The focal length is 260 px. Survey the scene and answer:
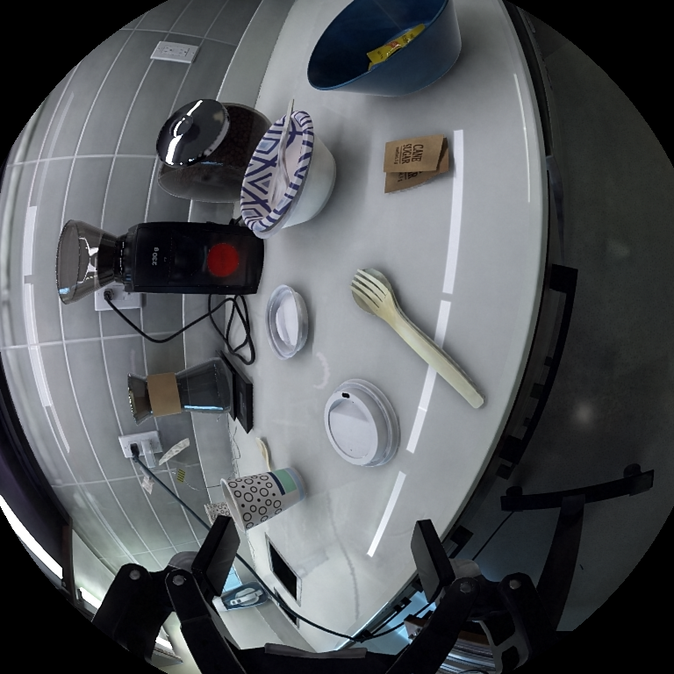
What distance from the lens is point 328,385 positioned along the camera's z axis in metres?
0.287

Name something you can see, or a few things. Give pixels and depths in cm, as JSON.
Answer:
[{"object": "brown sugar packet", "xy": [415, 177], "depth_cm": 17.6}, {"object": "paper bowl", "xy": [312, 204], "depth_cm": 24.6}, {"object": "dark blue bowl", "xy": [426, 59], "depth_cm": 10.5}, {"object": "paper cup", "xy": [240, 494], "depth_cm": 28.9}, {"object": "black coffee grinder", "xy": [83, 268], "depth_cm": 23.3}, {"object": "white cup lid", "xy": [286, 324], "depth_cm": 34.2}]

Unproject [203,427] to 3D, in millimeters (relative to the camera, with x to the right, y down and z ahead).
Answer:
(-360, 244, 605)

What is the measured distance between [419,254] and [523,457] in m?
1.057

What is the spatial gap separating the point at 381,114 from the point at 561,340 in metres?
0.286

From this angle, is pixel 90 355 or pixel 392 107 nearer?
pixel 392 107

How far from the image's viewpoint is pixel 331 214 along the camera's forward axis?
0.262 m

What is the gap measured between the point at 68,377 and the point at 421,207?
2.371 ft

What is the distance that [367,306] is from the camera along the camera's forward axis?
22.7 cm

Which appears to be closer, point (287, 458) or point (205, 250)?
point (205, 250)

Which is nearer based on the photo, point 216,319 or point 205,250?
point 205,250

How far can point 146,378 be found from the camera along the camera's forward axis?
0.422 m

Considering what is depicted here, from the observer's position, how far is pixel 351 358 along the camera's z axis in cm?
25.5

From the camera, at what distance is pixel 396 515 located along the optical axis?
219mm

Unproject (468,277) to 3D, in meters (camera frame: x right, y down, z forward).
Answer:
(0.090, -0.041, 0.159)

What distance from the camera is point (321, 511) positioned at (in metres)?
0.326

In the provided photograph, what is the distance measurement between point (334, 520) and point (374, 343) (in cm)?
26.6

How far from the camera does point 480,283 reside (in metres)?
0.153
